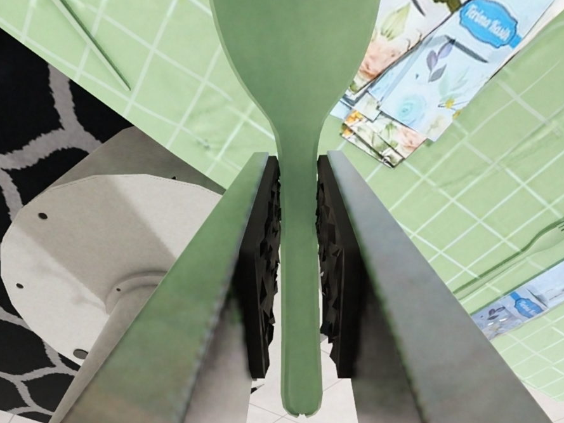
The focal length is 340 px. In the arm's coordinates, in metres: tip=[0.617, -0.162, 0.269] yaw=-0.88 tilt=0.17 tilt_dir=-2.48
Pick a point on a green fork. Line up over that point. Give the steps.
Green fork: at (554, 237)
Spot straight below the gripper: (297, 64)
Gap right in the image ≈ 0.261 m
Gap up in the image ≈ -0.169 m
Image right, in the arm's axes = (cos(yaw), sin(yaw)) = (cos(-0.88), sin(-0.88)) = (0.637, -0.771)
Image up, in the arm's axes = (-sin(yaw), cos(yaw)) = (0.771, 0.637)
Move = gap right × image right + gap up × image up = 0.261 × (0.637, -0.771) + (-0.169) × (0.771, 0.637) = (0.036, -0.309) m
New position = tip + move = (0.617, -0.162) + (0.036, -0.309) = (0.653, -0.471) m
Length of the move = √(0.036² + (-0.309)²) = 0.311 m
Already lined up (within 0.02 m)? 0.311 ≥ 0.02, so no
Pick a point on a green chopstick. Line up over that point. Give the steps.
Green chopstick: at (80, 30)
Spot straight below the gripper: (297, 64)
Gap right in the image ≈ -0.157 m
Gap up in the image ≈ 0.025 m
Image right, in the arm's axes = (cos(yaw), sin(yaw)) = (cos(-0.88), sin(-0.88)) = (0.637, -0.771)
Image up, in the arm's axes = (-sin(yaw), cos(yaw)) = (0.771, 0.637)
Move = gap right × image right + gap up × image up = -0.157 × (0.637, -0.771) + 0.025 × (0.771, 0.637) = (-0.081, 0.137) m
New position = tip + move = (0.617, -0.162) + (-0.081, 0.137) = (0.536, -0.025) m
Length of the move = √((-0.081)² + 0.137²) = 0.159 m
Already lined up (within 0.02 m)? 0.159 ≥ 0.02, so no
